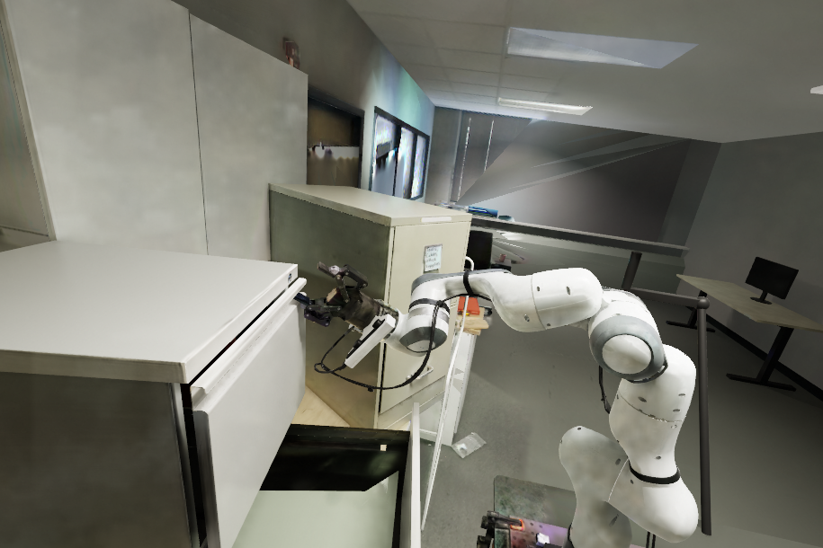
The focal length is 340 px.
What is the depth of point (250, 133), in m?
1.174
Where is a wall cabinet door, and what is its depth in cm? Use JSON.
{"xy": [73, 71], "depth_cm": 66.7}
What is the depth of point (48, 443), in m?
0.398
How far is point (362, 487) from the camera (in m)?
0.896
